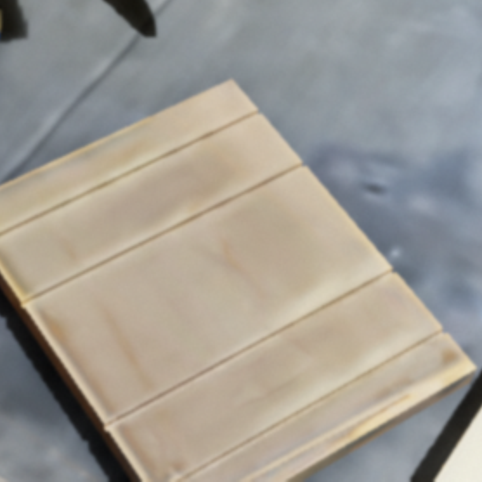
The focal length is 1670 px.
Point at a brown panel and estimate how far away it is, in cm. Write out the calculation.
Pixel: (212, 364)
Opposite edges: (107, 136), (331, 464)
Apparent span = sqrt((331 - 107)^2 + (464 - 136)^2) = 397 px
True span ≈ 13.8 cm
Distance from the camera = focal length * true span / apparent span = 1670 * 13.8 / 397 = 58.1 cm
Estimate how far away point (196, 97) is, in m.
0.60
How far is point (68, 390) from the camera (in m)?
0.53
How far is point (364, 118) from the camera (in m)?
0.61
